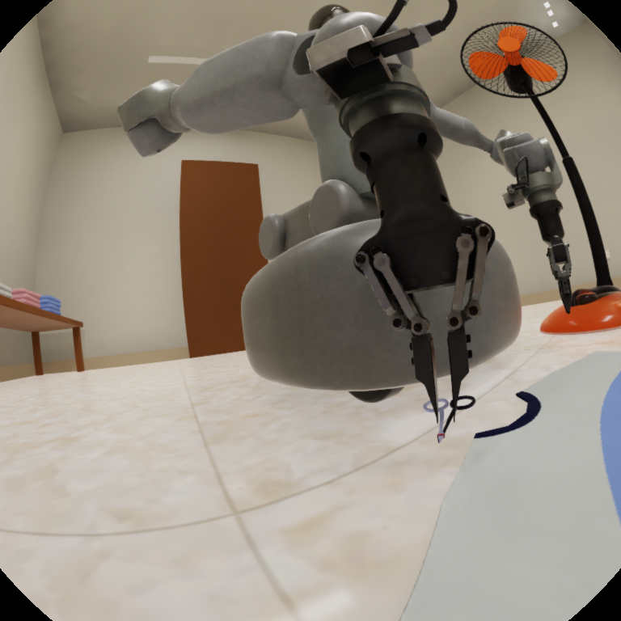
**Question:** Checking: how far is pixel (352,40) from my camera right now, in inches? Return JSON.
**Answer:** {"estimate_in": 4.0}

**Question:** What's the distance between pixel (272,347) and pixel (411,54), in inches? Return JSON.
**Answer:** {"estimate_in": 15.6}

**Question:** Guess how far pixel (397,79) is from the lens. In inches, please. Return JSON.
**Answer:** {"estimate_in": 5.4}

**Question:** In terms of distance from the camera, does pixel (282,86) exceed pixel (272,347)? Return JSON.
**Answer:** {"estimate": false}

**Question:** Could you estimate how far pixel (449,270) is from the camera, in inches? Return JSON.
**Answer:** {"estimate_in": 5.8}

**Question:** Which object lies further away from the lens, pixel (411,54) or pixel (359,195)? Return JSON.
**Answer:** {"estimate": "pixel (359,195)"}

